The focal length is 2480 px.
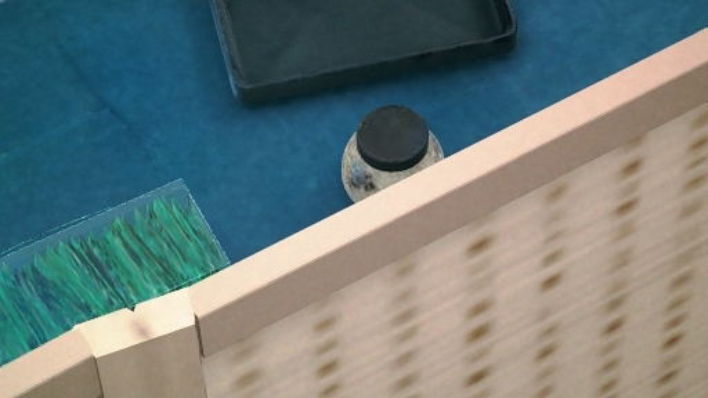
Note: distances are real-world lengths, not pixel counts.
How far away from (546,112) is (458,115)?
1283 millimetres

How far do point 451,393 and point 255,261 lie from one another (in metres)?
0.20

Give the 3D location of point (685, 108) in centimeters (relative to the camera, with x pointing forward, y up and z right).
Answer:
(108.5, 4.0, 14.5)

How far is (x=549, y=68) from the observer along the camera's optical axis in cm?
236.4

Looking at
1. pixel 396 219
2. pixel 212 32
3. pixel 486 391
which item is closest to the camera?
pixel 396 219

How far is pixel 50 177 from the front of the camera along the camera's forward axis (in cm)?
230.6

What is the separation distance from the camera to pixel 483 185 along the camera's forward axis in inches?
40.99

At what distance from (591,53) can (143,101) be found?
0.43m

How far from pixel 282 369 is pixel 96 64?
1.34 m

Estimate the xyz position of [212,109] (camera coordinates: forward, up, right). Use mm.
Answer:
(2347, 84, -134)

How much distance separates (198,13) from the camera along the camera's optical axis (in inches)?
95.12

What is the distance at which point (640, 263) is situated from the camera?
3.879ft

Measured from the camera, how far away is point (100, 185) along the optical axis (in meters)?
2.30

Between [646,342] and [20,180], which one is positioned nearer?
[646,342]

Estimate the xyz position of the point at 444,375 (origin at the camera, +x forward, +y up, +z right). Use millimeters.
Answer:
(1158, -82, 42)

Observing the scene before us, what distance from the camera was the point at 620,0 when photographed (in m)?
2.41

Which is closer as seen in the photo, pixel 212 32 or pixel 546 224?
pixel 546 224

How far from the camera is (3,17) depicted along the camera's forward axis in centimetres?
242.0

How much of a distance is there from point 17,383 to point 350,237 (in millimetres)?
148

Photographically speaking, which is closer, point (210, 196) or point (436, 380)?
point (436, 380)

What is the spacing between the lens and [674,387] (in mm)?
1308

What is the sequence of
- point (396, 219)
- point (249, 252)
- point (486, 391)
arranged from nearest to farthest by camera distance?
point (396, 219), point (486, 391), point (249, 252)
